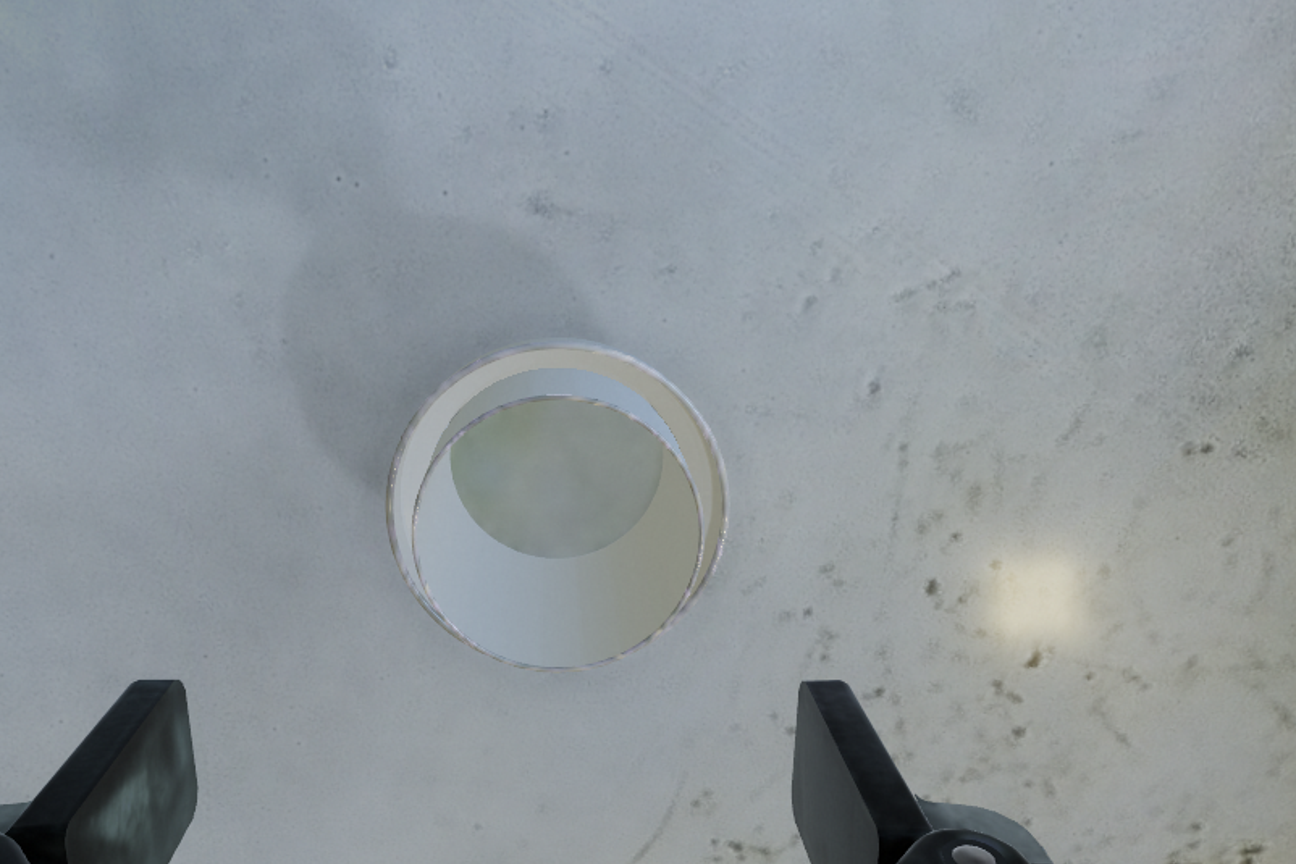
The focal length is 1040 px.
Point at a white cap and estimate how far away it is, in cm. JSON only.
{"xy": [524, 519], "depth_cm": 27.0}
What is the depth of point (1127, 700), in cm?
28.6
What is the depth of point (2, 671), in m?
0.28
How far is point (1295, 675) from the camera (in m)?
0.28
